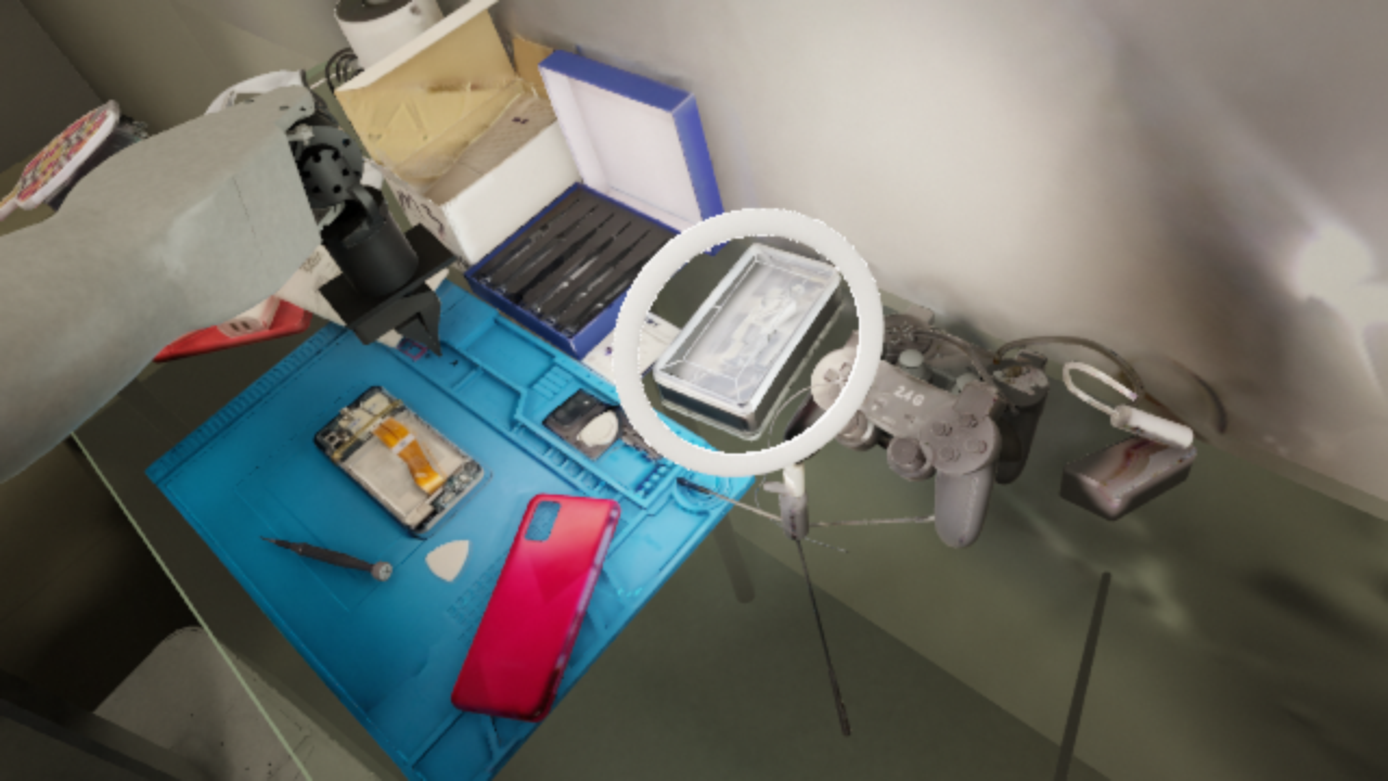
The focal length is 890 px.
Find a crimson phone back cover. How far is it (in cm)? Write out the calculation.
Pixel: (515, 684)
Edge pixels: (495, 715), (577, 497)
Span in the image = √((577 − 495)² + (715 − 497)²) = 233 px
Real span ≈ 16.4 cm
Depth = focal length × real span / span in the image = 890 × 16.4 / 233 = 62.6 cm
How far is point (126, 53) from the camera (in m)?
2.12
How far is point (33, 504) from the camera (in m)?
1.90
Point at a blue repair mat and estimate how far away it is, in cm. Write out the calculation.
Pixel: (280, 484)
Edge pixels: (296, 650), (560, 351)
Span in the image = √((560 − 296)² + (650 − 351)²) = 399 px
Real span ≈ 31.0 cm
Depth = focal length × real span / span in the image = 890 × 31.0 / 399 = 69.1 cm
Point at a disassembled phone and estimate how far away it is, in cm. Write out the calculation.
Pixel: (415, 482)
Edge pixels: (368, 490), (428, 423)
Span in the image = √((428 − 368)² + (490 − 423)²) = 90 px
Real span ≈ 7.2 cm
Depth = focal length × real span / span in the image = 890 × 7.2 / 90 = 71.2 cm
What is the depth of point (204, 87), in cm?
184.5
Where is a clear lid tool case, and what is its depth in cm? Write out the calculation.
Pixel: (731, 337)
Edge pixels: (695, 418), (800, 256)
Span in the image = √((800 − 695)² + (418 − 256)²) = 193 px
Real span ≈ 16.2 cm
Depth = focal length × real span / span in the image = 890 × 16.2 / 193 = 74.7 cm
